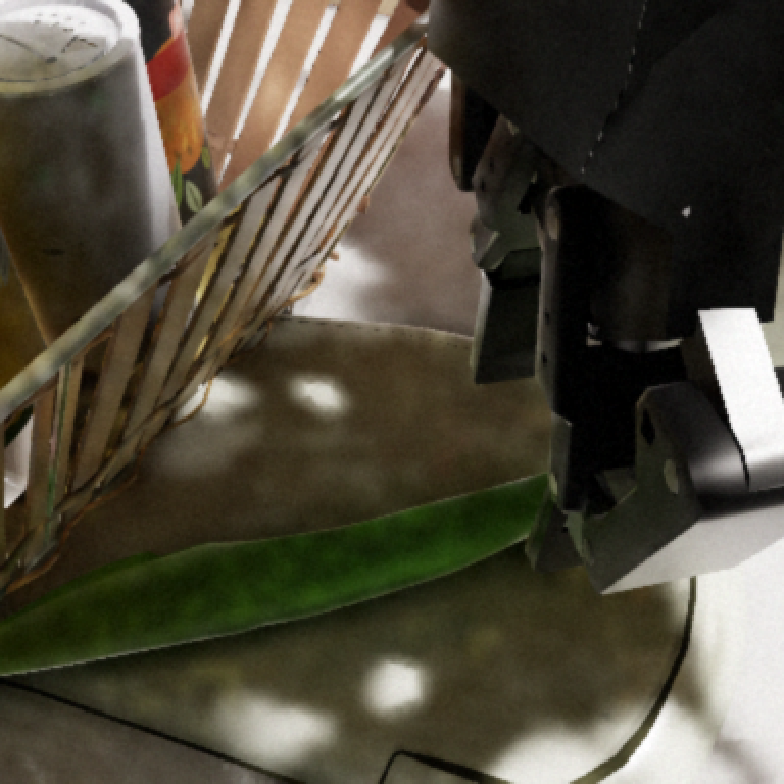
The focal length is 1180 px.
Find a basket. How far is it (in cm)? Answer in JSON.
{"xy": [276, 254], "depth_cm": 28.6}
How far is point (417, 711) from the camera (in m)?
0.262
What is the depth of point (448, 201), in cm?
37.8
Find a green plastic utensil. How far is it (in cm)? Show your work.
Location: (109, 595)
Edges: (261, 539), (278, 622)
Apparent size = sqrt((278 - 261)**2 + (622 - 539)**2) = 85 px
True size ~ 2.0 cm
Depth = focal length * true size / apparent size = 1180 * 2.0 / 85 = 27.8 cm
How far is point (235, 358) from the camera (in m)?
0.321
